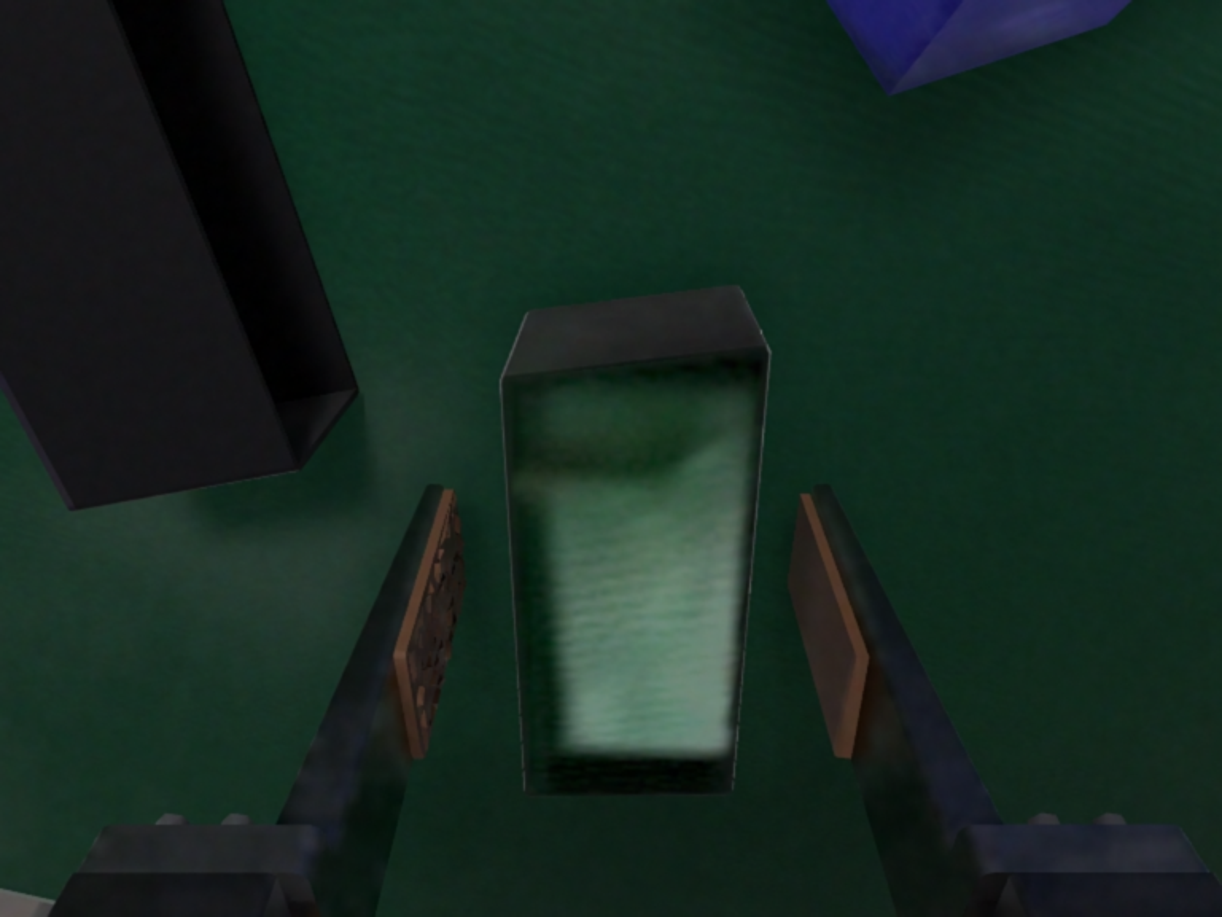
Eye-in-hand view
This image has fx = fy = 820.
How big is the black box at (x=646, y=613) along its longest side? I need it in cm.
Around 10.5 centimeters.
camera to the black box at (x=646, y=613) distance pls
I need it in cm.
Around 15.7 centimeters.
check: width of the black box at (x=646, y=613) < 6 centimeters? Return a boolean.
True
